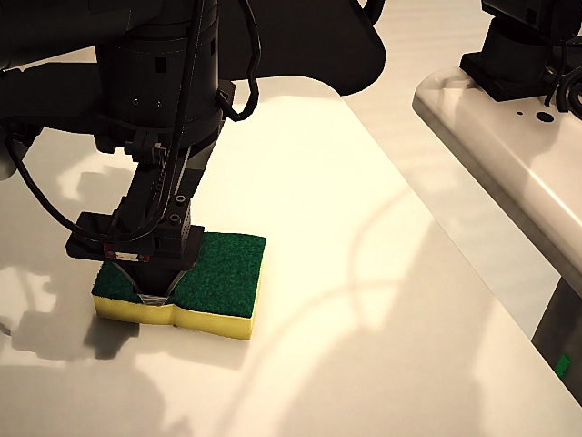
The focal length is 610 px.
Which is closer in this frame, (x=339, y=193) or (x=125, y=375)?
(x=125, y=375)

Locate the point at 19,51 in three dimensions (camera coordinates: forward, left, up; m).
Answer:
(0.224, 0.099, 0.061)

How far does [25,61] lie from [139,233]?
80mm

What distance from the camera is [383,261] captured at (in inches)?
18.24

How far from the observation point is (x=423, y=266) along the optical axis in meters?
0.464

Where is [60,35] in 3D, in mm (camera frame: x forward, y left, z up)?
(230, 86, 68)

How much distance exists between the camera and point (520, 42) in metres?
0.539

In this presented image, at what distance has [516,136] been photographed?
1.732 ft

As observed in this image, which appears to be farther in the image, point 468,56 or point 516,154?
point 468,56

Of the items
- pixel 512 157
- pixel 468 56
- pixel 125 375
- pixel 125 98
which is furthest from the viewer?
pixel 468 56

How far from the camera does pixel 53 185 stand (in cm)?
48.4

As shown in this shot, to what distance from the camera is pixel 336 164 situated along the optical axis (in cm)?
54.5

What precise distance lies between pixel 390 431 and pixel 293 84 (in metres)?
0.387

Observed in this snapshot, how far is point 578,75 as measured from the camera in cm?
56.8

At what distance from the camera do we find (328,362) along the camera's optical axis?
0.392 meters

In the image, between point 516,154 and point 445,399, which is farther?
point 516,154

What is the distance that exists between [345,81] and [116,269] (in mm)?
964

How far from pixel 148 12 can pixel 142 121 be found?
59 millimetres

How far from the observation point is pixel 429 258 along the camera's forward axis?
472 millimetres

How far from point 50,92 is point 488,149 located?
0.361 metres

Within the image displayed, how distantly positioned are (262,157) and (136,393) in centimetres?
24.7

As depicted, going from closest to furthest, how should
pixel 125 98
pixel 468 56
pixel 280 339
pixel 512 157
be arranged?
1. pixel 125 98
2. pixel 280 339
3. pixel 512 157
4. pixel 468 56

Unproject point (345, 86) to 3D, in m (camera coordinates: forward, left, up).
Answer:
(1.273, -0.113, 0.275)
